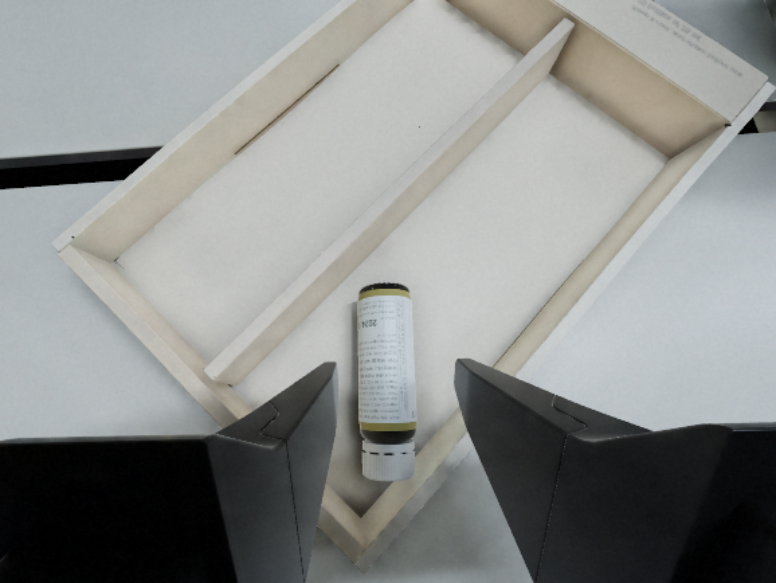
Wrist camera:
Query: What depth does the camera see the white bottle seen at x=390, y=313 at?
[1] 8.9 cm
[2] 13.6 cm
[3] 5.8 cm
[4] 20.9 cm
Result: 2
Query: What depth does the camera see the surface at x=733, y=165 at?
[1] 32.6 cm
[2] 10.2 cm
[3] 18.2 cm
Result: 3
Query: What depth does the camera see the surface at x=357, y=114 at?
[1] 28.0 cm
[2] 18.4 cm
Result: 2
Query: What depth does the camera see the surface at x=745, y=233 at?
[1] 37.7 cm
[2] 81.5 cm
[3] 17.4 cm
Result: 3
